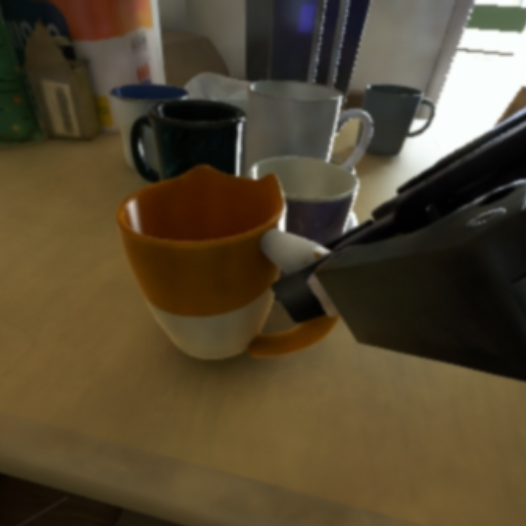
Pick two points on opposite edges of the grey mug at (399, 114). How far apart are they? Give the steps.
Physical span: about 11.2 cm
Opposite edges: (399, 85), (399, 153)
Apparent span = 153 - 85 = 68 px
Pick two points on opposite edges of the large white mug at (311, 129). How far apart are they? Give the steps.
Physical span: about 12.7 cm
Opposite edges: (246, 129), (372, 129)
Apparent span = 372 - 246 = 126 px
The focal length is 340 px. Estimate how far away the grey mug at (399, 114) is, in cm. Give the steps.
Distance = focal length * physical span / apparent span = 340 * 11.2 / 68 = 56.0 cm
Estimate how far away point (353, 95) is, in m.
1.312
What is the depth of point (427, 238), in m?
0.062
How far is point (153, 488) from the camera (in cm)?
17.3
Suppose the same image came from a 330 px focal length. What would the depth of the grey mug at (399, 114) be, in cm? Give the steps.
Distance = focal length * physical span / apparent span = 330 * 11.2 / 68 = 54.4 cm
